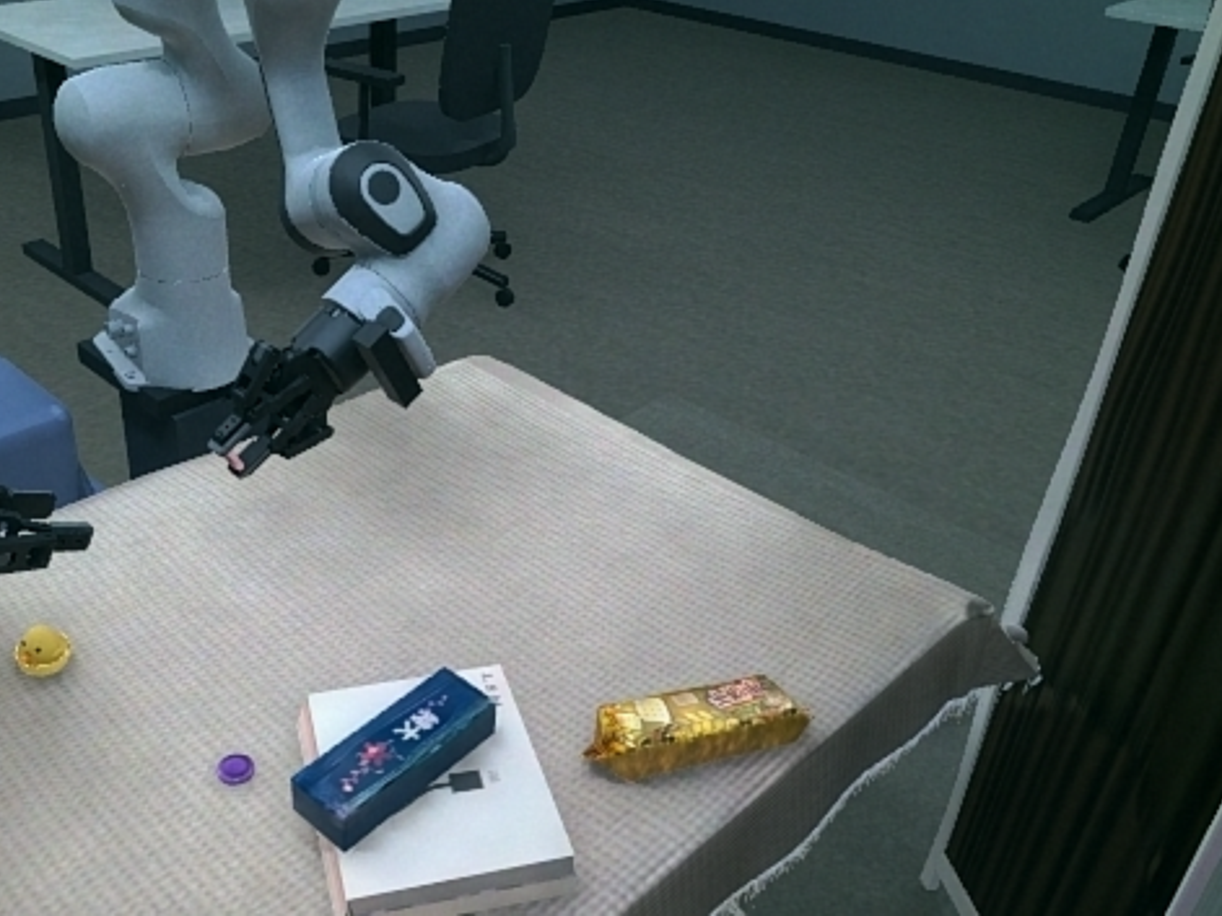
Find the true width of the dark blue long box at 390,766. Answer in cm. Number only. -> 6.6
I'm curious how wide the golden snack package at 647,743 is. Answer in cm. Number only. -> 6.0
How long would the dark blue long box at 390,766 be if I held it up to a ruler in cm? Number only. -> 16.8
Sanity check: how long is the golden snack package at 647,743 really in cm? Number only. -> 18.5
